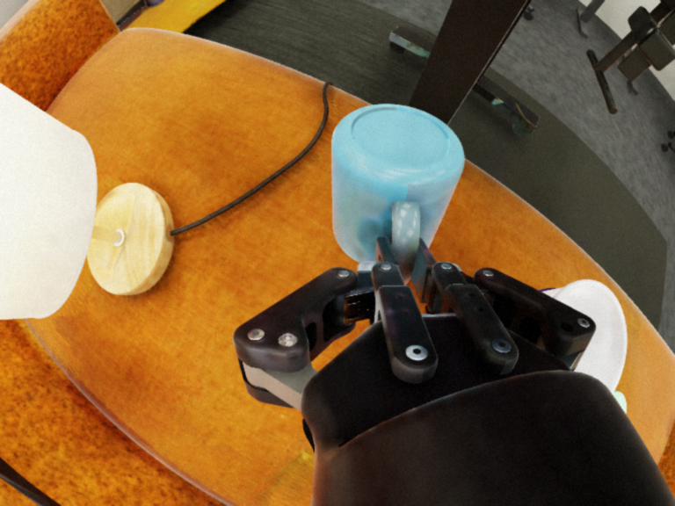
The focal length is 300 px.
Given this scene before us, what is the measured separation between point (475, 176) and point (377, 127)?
0.787 feet

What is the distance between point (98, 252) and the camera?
0.26m

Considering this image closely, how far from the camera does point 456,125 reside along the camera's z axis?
2.825 ft

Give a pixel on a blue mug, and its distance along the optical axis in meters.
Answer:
[390, 176], 0.141 meters

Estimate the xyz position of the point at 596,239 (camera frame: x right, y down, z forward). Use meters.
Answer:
(0.980, -0.052, 0.845)

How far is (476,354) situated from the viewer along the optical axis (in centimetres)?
7.6

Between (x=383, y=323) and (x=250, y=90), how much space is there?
350 mm

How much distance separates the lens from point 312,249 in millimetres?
288

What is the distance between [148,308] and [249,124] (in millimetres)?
232

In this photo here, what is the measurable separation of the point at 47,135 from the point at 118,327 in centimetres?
23.7

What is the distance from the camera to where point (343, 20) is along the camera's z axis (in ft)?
3.03

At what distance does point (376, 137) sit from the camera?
157 mm

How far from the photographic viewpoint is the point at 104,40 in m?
0.36

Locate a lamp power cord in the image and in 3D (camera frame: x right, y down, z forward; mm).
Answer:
[307, 150], at (-32, -107, 301)

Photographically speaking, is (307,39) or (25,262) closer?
(25,262)

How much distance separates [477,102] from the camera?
89.6 cm

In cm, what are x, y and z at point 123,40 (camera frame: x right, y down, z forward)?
(-40.7, -40.3, 36.8)

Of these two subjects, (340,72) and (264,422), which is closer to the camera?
(264,422)

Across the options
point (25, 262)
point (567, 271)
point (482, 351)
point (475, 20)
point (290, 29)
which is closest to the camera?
point (482, 351)
